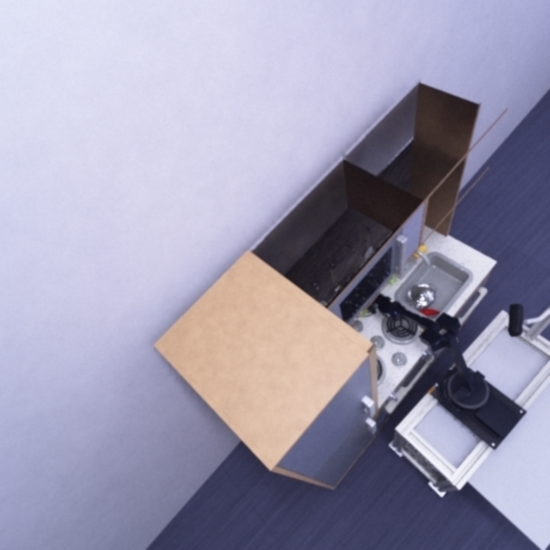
- Say whether the freezer door at [303, 460] sits closer to the lens than the silver pot lid at [420, 296] does.
= yes
- How much distance lies between the microwave door at [351, 296] and the point at [361, 7], point to point? In m, please. Digits only.
= 0.66
- Who's closer to the camera, the point at [174, 430] or the point at [369, 379]?
= point at [369, 379]
- At what distance from the camera does the microwave door at [351, 296] appear? In m, please. Digits only.
= 1.00
